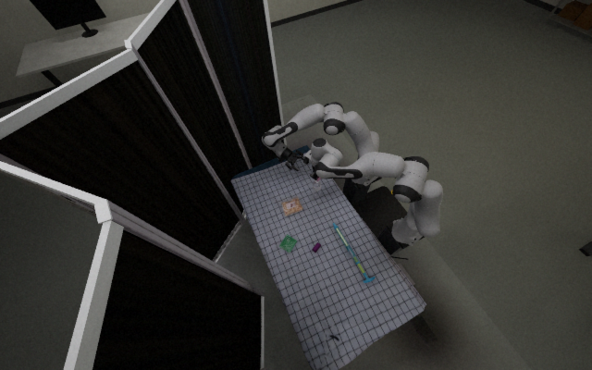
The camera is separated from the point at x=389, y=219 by 2.09m.
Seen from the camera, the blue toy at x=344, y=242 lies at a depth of 1.47m.
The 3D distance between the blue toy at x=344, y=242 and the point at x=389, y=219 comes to 0.83m.
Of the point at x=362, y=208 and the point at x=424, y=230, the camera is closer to the point at x=424, y=230.
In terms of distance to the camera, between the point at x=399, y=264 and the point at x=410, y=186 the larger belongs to the point at x=399, y=264.
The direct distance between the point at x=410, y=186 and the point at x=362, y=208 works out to 1.25m.
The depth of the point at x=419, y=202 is 1.04m.
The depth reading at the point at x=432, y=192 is 0.96m.
